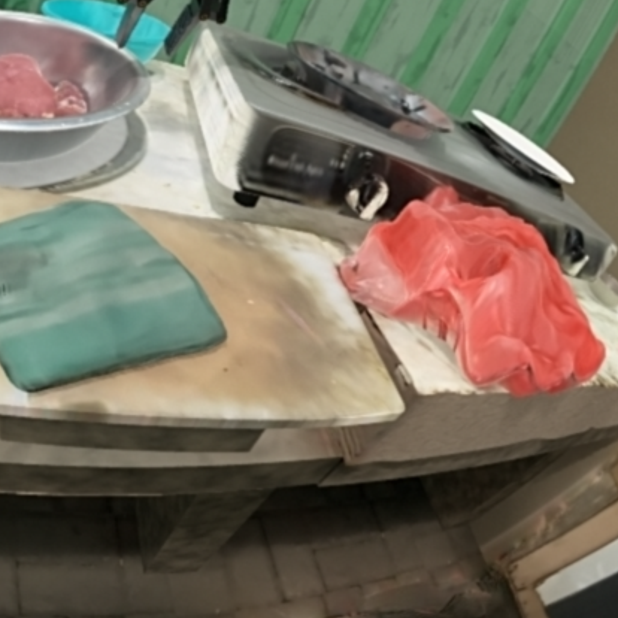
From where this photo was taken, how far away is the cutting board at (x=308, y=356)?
In this image, the depth of the cutting board at (x=308, y=356) is roughly 14.5 inches.

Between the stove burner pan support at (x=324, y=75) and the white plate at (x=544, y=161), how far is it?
The actual distance between the white plate at (x=544, y=161) and the stove burner pan support at (x=324, y=75) is close to 21.0 inches.

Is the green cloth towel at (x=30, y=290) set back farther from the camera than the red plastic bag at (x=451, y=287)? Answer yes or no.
no

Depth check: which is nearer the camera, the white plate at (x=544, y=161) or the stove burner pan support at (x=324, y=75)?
Between the stove burner pan support at (x=324, y=75) and the white plate at (x=544, y=161), the nearer to the camera turns out to be the stove burner pan support.

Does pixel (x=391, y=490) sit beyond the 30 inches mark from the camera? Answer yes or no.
yes

